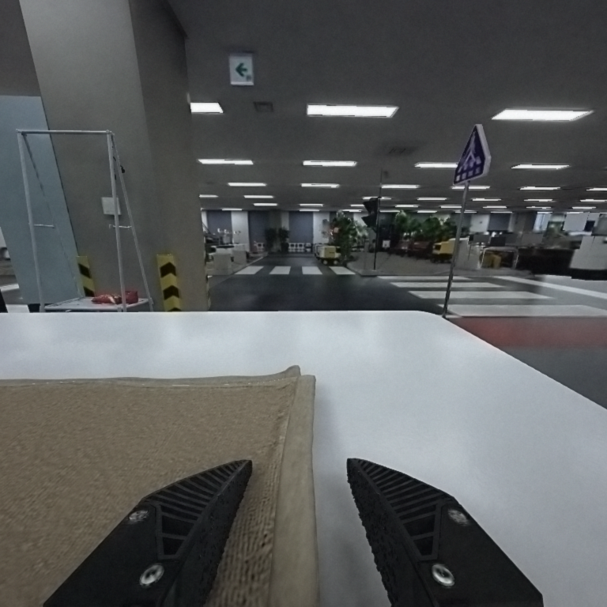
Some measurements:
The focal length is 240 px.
(1) Depth estimate for the spot at <307, 364>, please. (in centimetres) A rough figure will do.
Solution: 27 centimetres
(2) Estimate depth: the spot at <186, 391>. (in centimetres) A rough figure will do.
Solution: 21 centimetres
(3) With the spot at <220, 454> as zero, what's the depth of the rack at pixel <118, 246>? (in centimetres) A rough figure will do.
Solution: 140 centimetres
(4) Need depth of the spot at <349, 571> from the camera. (in centimetres) A rough figure will do.
Solution: 10 centimetres
(5) From the camera's point of view, how much farther is the spot at <26, 372> than the spot at <587, 450>? (in centimetres) A rough figure will do.
Solution: 9 centimetres
(6) Say the depth of the spot at <164, 377>. (in centimetres) A rough figure will do.
Solution: 24 centimetres
